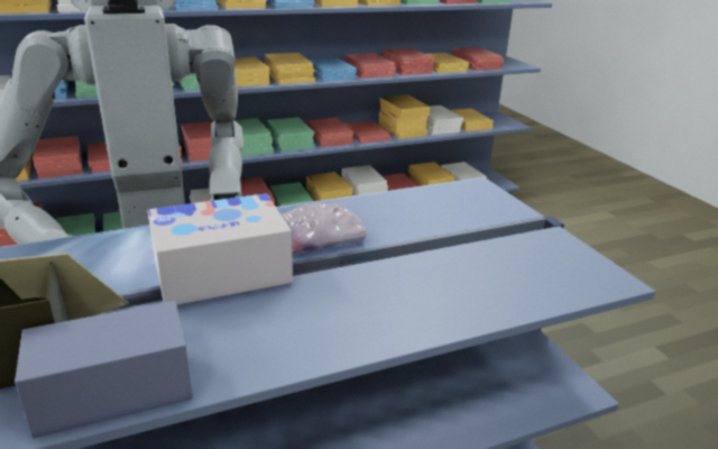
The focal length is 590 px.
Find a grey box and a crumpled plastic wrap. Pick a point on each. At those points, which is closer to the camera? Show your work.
Grey box: at (93, 390), depth: about 86.2 cm
Crumpled plastic wrap: at (329, 218), depth: about 136.9 cm
Comparison: 86.2 < 136.9
Answer: grey box
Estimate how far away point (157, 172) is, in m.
1.64
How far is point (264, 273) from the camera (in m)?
1.20
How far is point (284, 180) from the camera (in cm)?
322.3
